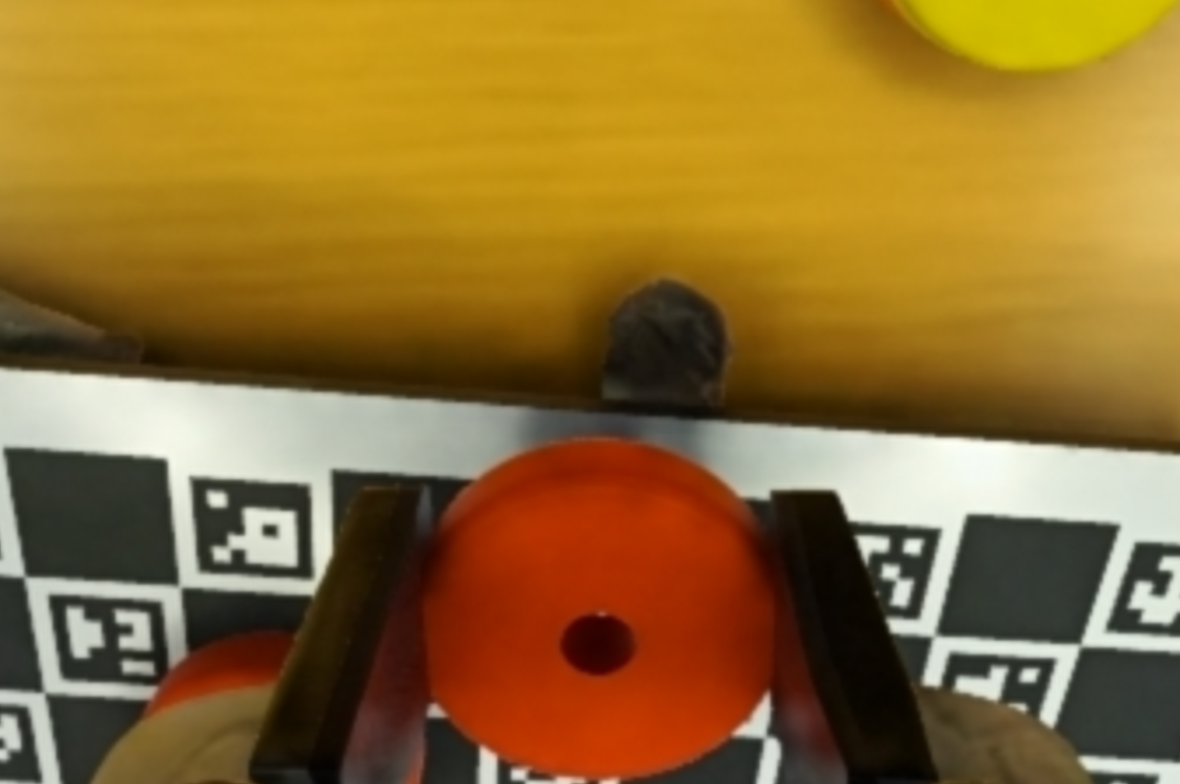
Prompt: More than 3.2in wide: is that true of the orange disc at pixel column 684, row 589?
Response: no

